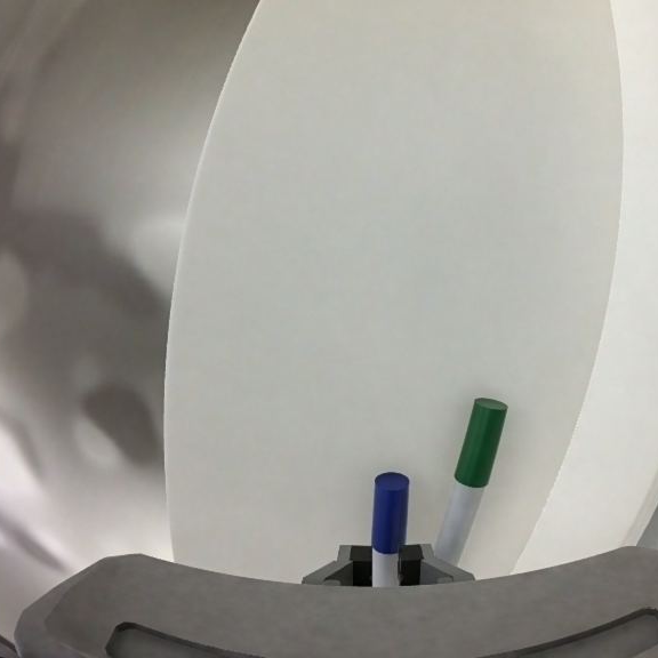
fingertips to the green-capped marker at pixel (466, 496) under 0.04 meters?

no

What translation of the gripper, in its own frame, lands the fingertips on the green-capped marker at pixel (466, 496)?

0.041 meters right / 0.022 meters up / 0.018 meters forward

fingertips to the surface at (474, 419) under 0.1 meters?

yes

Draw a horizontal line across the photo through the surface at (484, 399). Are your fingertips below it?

yes

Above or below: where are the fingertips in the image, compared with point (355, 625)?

above

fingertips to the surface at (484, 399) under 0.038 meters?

no

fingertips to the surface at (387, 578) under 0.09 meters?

yes

